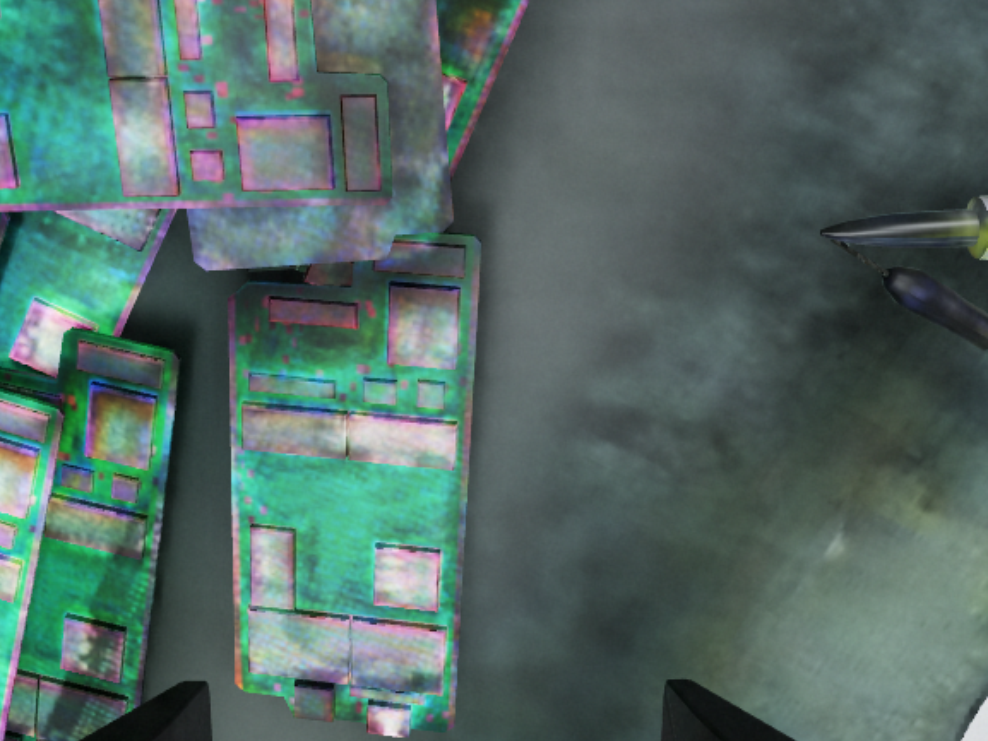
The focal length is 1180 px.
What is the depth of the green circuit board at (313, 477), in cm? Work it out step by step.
Physical size ≈ 3.9 cm
Endpoints: (231, 473), (467, 487)
Size in pixels = √((467 − 231)² + (487 − 473)²) = 236 px
Distance = focal length × physical size ÷ size in pixels = 1180 × 3.9 ÷ 236 = 19.5 cm
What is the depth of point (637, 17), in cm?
17.2
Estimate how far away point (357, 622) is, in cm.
20.1
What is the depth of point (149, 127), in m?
0.17
